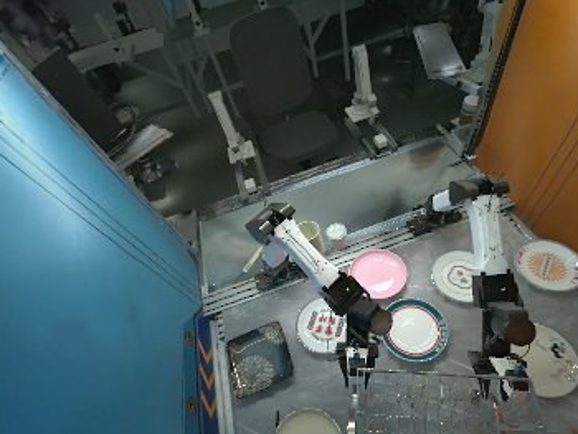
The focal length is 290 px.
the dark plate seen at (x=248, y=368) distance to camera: 0.897 m.
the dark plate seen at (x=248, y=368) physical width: 0.195 m.
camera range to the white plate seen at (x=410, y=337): 0.872 m.
